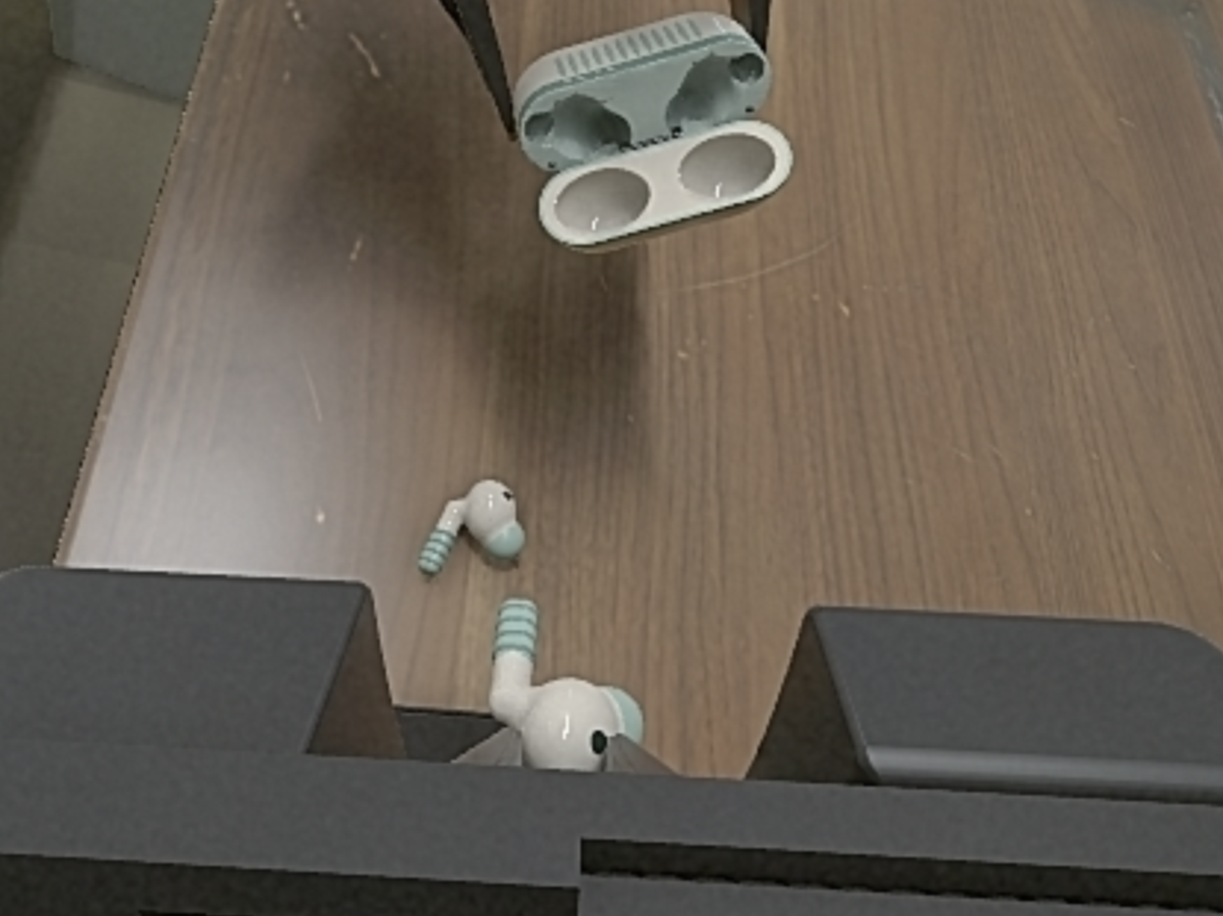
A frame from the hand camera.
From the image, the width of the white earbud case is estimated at 5.7 centimeters.
